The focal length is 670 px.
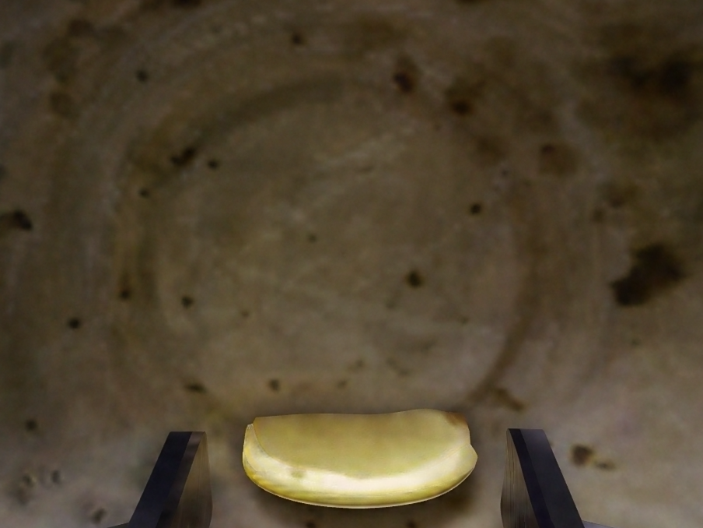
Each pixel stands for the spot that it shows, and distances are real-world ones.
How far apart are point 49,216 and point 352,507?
3.65 inches

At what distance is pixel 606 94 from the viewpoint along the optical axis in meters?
0.130

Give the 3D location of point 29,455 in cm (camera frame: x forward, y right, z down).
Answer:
(14.7, -7.0, 4.2)

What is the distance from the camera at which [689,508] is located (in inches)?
5.33

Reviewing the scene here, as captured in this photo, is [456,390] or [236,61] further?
[456,390]

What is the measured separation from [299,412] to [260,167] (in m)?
0.059

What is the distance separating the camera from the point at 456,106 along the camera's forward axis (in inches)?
5.44

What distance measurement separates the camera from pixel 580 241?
0.147m

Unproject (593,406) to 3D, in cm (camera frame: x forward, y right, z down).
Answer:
(15.5, 5.6, 3.3)

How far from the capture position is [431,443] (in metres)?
0.155

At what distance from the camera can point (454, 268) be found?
0.148m

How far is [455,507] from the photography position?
166 millimetres

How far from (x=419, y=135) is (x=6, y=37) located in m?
0.078

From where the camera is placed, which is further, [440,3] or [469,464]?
[469,464]

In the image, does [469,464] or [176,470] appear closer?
[176,470]

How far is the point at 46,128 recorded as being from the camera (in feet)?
0.436

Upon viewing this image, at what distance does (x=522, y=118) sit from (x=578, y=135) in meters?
0.012
